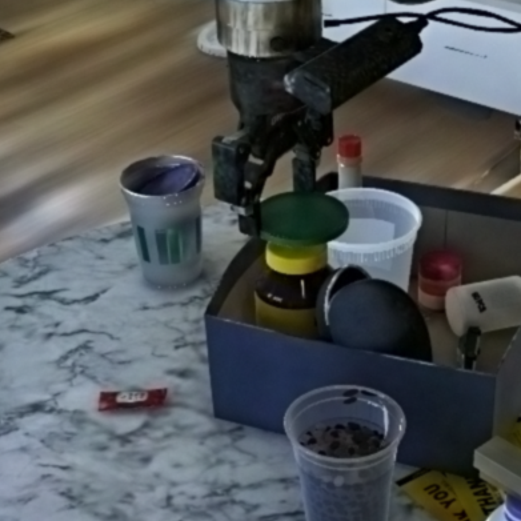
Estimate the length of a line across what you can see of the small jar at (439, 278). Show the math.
True size ≈ 6.7 cm
Edge pixels: (439, 250), (439, 314)
Apparent size = 314 - 250 = 64 px
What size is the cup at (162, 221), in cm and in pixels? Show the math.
True size ≈ 14.5 cm
Edge pixels: (162, 155), (162, 286)
Apparent size = 286 - 155 = 131 px
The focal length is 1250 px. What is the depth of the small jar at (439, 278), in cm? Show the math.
Depth = focal length × true size / apparent size = 1250 × 6.7 / 64 = 130.9 cm
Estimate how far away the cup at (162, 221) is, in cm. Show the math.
Depth = focal length × true size / apparent size = 1250 × 14.5 / 131 = 138.4 cm
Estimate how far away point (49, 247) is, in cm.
146.2
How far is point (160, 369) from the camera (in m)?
1.241
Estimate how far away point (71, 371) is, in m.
1.245
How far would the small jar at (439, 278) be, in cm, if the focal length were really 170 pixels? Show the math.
Depth = focal length × true size / apparent size = 170 × 6.7 / 64 = 17.8 cm
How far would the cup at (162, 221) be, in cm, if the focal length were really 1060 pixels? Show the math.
Depth = focal length × true size / apparent size = 1060 × 14.5 / 131 = 117.3 cm
